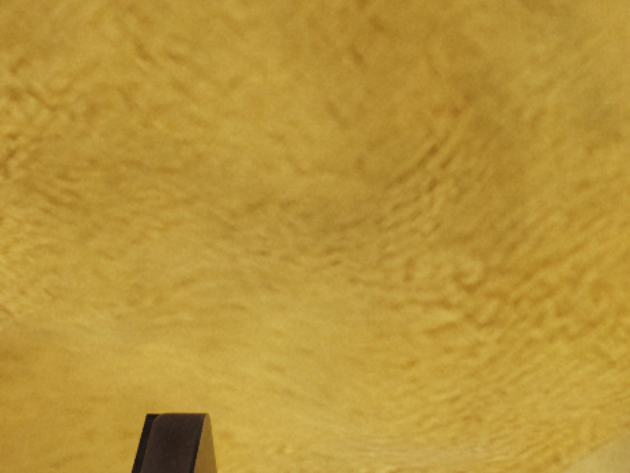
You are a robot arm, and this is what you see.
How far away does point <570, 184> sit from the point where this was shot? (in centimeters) 15.1 centimeters
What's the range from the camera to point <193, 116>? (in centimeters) 13.8 centimeters
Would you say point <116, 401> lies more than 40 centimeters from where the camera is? No
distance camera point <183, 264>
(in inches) 6.3 inches
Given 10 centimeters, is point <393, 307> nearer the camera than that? No
